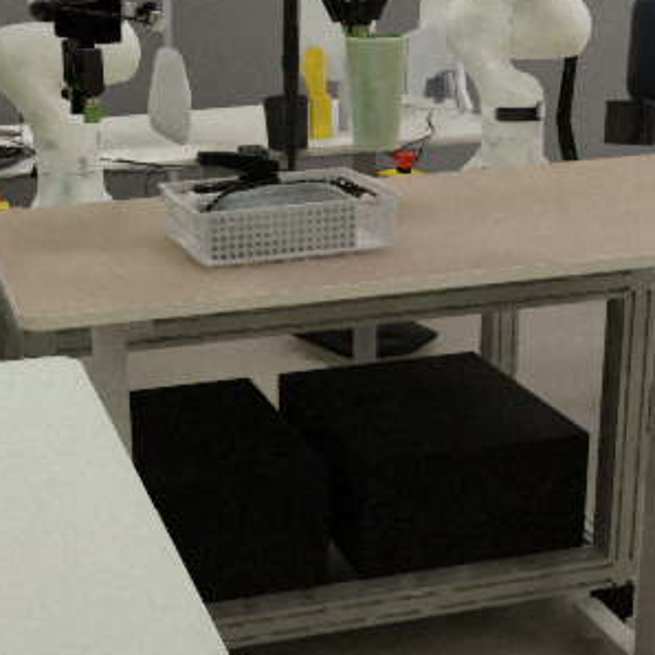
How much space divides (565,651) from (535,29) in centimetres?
112.7

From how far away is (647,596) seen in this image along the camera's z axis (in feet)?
8.06

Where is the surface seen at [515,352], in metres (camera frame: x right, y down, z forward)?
(0.396, 0.054, 3.073)

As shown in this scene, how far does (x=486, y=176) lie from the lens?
2403 mm

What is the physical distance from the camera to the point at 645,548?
244.7 cm

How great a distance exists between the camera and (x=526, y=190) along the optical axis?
2299 millimetres

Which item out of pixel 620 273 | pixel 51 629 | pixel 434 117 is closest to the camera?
pixel 51 629

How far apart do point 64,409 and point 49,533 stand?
0.28m

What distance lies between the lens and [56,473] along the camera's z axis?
1.24 meters

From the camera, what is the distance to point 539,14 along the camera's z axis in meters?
2.52

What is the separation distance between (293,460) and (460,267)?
76.0 centimetres

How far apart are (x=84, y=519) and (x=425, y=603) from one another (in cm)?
150.7

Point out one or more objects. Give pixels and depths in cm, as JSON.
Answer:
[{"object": "green cup", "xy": [381, 84], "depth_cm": 198.8}, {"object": "white basket", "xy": [183, 238], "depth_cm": 193.8}, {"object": "black stapler", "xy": [225, 165], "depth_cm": 196.4}]

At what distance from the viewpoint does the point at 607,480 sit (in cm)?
264.3

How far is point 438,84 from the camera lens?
10.424 ft

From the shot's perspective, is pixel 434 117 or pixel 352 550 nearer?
pixel 352 550

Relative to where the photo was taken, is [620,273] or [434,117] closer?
[620,273]

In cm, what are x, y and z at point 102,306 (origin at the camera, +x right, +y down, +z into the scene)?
(-27.1, -2.5, 170.2)
